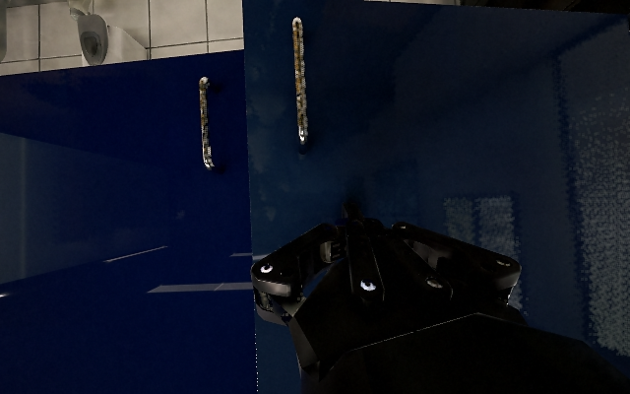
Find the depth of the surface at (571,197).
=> 19.9 centimeters
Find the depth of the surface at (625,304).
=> 19.9 centimeters
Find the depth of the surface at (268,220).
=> 16.9 centimeters
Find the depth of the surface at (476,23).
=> 19.8 centimeters
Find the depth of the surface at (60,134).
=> 24.4 centimeters
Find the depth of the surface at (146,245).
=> 23.3 centimeters
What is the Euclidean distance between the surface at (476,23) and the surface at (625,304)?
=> 33.5 centimeters
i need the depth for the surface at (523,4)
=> 41.0 centimeters
